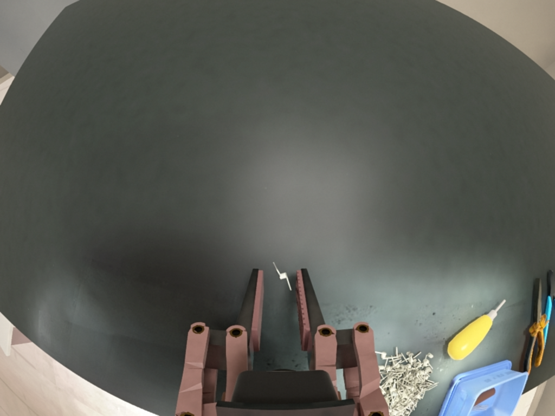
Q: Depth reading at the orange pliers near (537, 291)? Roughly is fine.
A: 17cm.
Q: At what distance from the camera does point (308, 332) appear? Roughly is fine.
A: 11cm.
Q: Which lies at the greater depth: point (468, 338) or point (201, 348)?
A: Point (468, 338).
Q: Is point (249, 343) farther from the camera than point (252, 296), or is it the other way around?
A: Point (252, 296).
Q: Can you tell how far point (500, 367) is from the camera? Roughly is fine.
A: 16cm.
